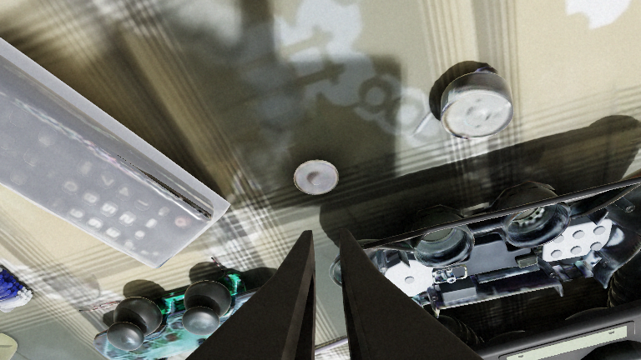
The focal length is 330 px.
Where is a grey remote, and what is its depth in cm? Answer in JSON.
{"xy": [50, 122], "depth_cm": 12.9}
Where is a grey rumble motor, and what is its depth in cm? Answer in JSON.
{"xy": [489, 111], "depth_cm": 12.7}
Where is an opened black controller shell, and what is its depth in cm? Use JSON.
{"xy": [599, 235], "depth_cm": 17.3}
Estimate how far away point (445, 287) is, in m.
0.189
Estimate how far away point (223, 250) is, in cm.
19.1
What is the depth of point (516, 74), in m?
0.140
